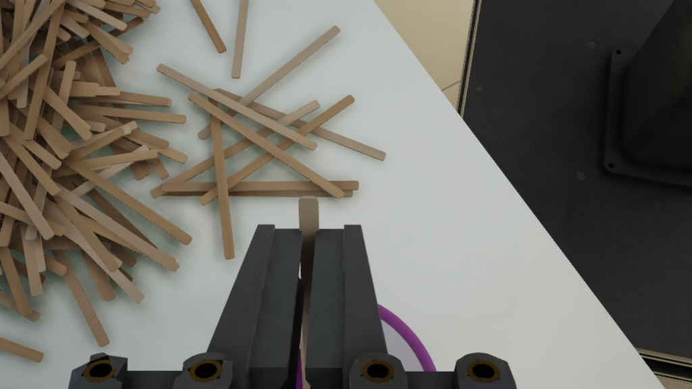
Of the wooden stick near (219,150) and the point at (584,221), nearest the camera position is the wooden stick near (219,150).
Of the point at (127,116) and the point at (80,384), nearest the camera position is the point at (80,384).
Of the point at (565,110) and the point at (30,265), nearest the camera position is the point at (30,265).
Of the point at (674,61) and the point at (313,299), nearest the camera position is the point at (313,299).
